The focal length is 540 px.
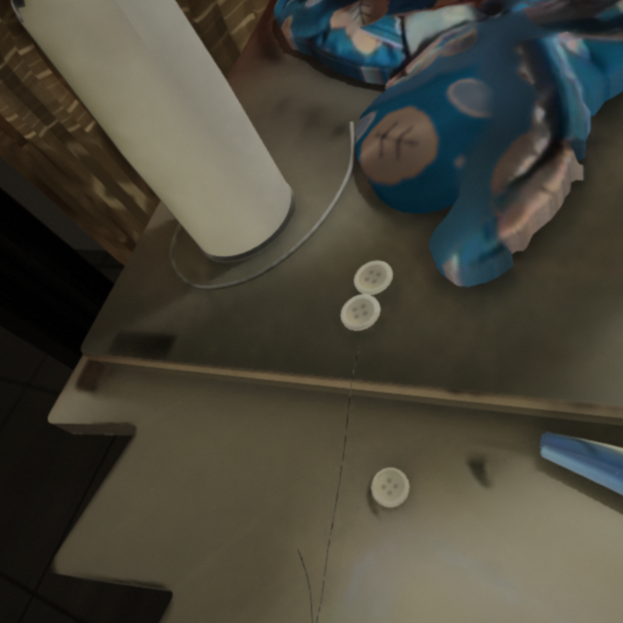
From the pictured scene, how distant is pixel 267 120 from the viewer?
303 millimetres

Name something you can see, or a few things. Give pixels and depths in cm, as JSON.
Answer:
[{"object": "white cylinder", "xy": [226, 191], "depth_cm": 21.8}, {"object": "thin grey cord", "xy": [271, 266], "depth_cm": 23.5}, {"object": "single white button", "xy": [388, 483], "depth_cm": 18.4}]

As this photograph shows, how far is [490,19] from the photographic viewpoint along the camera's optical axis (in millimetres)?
239

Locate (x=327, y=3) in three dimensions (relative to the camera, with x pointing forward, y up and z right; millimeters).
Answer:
(312, 179, 9)

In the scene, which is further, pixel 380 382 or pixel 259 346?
pixel 259 346

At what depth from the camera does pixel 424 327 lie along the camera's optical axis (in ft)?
0.622

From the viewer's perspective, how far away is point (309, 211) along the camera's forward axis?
24.7cm

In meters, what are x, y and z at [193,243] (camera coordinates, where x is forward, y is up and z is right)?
(0.269, 0.034, -0.059)

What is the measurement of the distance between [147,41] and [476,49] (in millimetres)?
140

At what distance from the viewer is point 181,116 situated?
192 millimetres

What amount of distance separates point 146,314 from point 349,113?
14.4 cm

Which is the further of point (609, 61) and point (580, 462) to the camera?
point (609, 61)

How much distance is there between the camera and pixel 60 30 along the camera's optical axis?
0.166 m

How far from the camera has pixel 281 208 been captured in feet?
0.794

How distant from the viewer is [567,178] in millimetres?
189

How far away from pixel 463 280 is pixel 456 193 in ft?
0.135

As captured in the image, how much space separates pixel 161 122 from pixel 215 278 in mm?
78

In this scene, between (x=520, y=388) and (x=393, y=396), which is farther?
(x=393, y=396)
